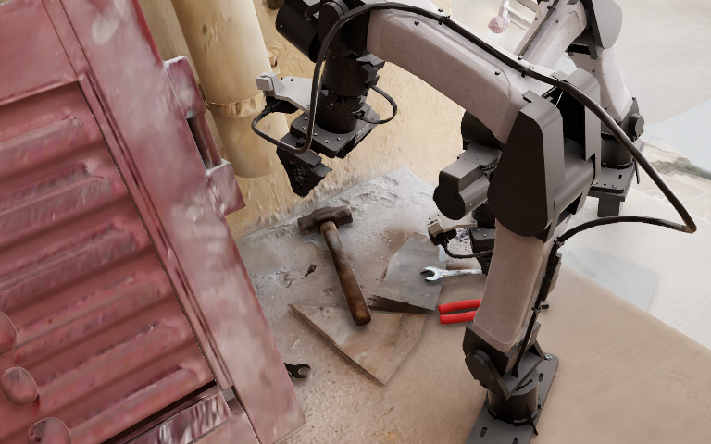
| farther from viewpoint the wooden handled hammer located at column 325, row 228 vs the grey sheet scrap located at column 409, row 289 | the wooden handled hammer |
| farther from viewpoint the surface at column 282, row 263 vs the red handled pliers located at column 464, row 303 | the surface at column 282, row 263 |
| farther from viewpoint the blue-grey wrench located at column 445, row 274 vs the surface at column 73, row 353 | the blue-grey wrench located at column 445, row 274 |
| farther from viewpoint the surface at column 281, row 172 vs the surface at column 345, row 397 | the surface at column 281, row 172 |
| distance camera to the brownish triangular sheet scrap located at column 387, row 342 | 925 millimetres |
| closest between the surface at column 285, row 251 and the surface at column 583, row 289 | the surface at column 583, row 289 |
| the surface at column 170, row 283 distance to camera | 720 millimetres |
